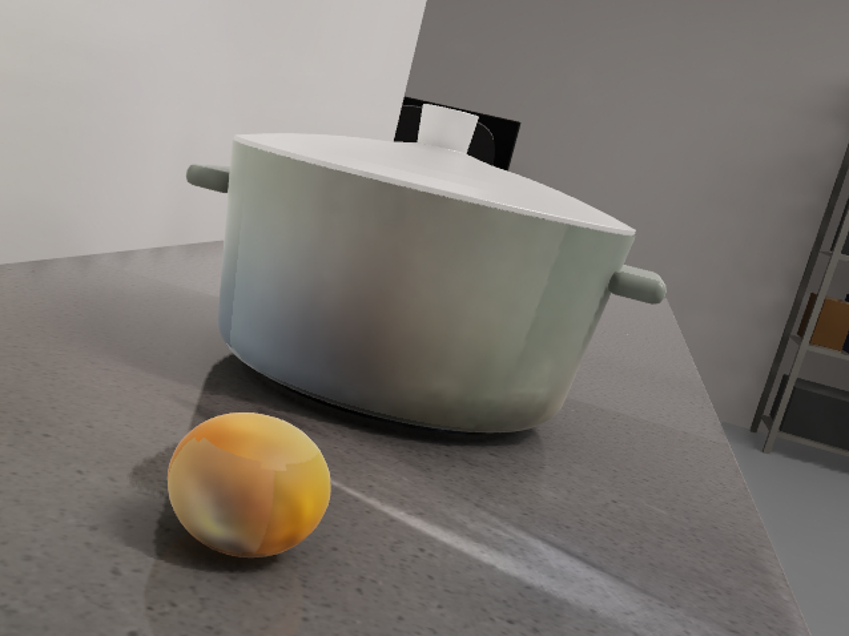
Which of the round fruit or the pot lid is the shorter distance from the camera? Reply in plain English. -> Pretty sure it's the round fruit.
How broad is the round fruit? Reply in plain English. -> 5.7 centimeters
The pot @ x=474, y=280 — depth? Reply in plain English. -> About 47.6 centimeters from the camera.
